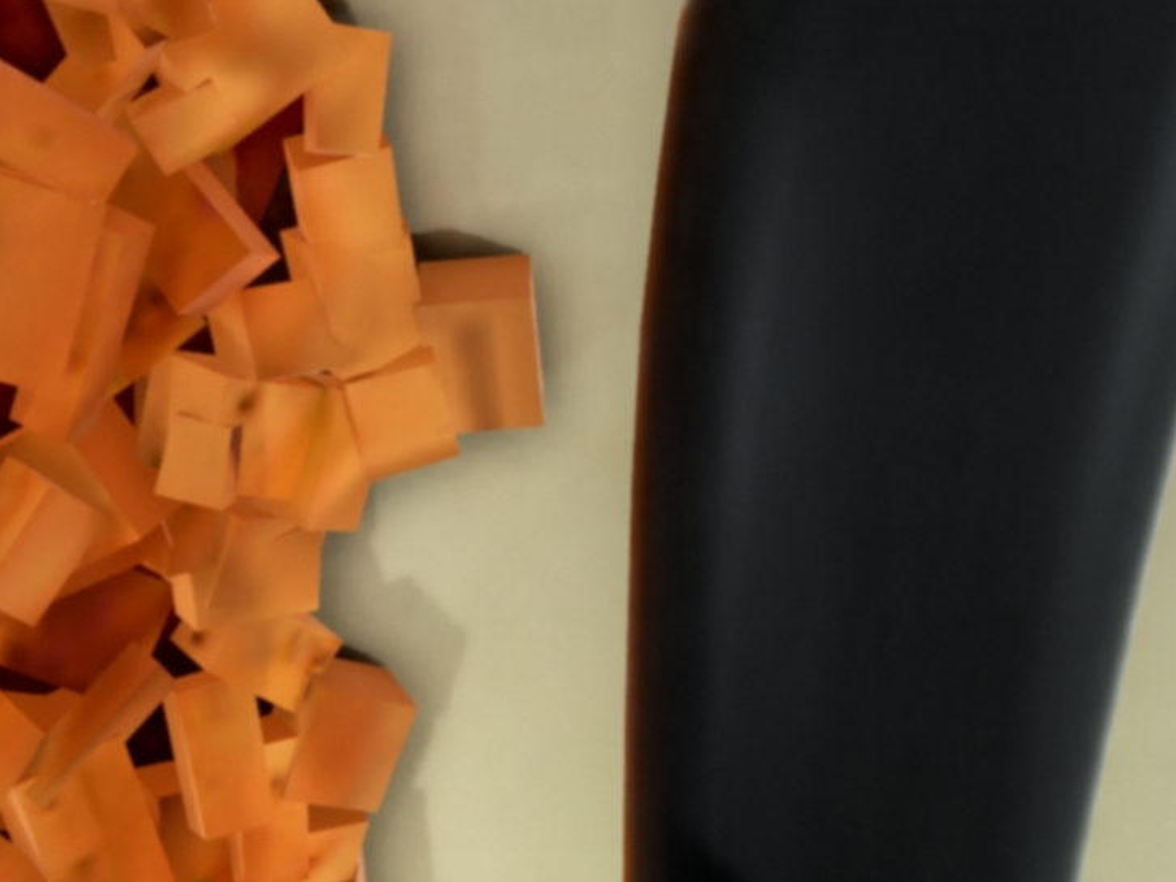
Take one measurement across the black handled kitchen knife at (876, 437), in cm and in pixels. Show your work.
True size ≈ 1.6 cm
Edge pixels: (637, 376), (1162, 510)
Size in the image = √((1162 − 637)² + (510 − 376)²) = 542 px
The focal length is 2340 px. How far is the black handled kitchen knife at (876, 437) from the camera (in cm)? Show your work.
Depth = focal length × true size ÷ size in the image = 2340 × 1.6 ÷ 542 = 6.9 cm
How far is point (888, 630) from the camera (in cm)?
7.2
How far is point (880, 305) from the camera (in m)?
0.07
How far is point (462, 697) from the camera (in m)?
0.15
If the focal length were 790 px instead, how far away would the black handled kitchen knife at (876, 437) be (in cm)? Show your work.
Depth = focal length × true size ÷ size in the image = 790 × 1.6 ÷ 542 = 2.3 cm
